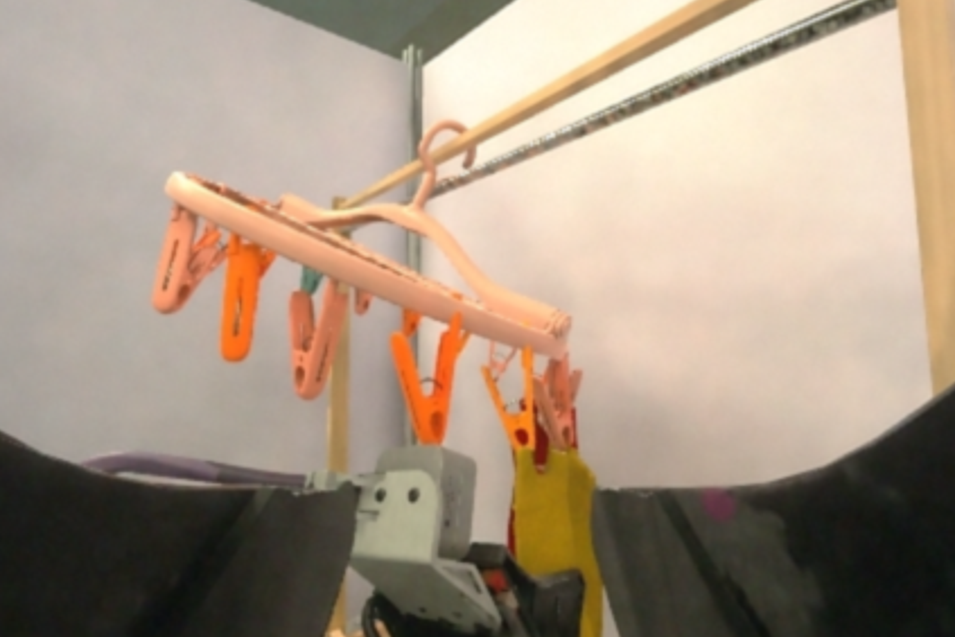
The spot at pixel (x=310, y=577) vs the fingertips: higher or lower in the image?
lower
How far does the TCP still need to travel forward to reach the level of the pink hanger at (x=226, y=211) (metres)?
0.16
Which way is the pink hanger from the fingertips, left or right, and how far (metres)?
0.13 to the left
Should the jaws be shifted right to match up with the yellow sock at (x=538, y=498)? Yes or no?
yes
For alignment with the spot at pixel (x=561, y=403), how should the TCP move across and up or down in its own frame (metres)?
0.06 to the right / 0.12 down
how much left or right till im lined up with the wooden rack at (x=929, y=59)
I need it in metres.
0.15 to the right
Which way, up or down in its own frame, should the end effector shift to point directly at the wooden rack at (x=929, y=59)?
up
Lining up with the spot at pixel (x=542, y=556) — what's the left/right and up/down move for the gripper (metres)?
0.04 to the right / 0.17 down
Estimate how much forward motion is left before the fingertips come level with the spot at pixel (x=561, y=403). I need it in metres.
0.22
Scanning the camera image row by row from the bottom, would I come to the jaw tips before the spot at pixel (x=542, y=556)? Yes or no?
no
